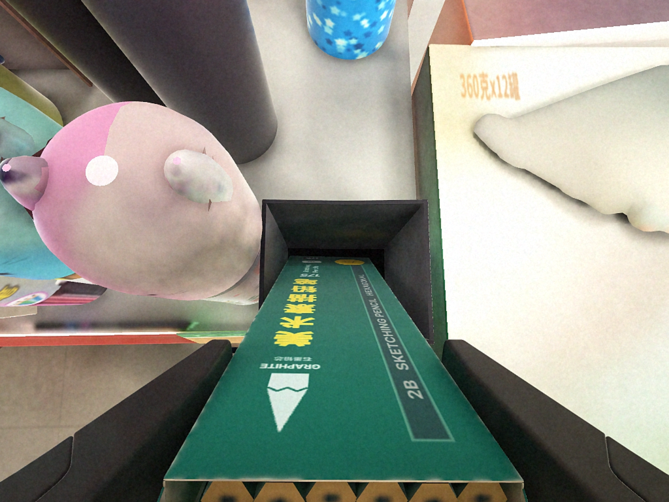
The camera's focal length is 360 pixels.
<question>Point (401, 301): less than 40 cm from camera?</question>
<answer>yes</answer>
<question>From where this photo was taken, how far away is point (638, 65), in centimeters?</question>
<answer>roughly 23 cm</answer>
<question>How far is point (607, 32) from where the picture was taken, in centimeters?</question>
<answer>roughly 23 cm</answer>
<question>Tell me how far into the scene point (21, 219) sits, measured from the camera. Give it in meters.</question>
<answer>roughly 0.11 m</answer>
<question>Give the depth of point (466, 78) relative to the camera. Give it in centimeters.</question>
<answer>roughly 22 cm</answer>
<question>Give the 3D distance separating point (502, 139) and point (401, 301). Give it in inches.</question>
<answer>roughly 4 in</answer>
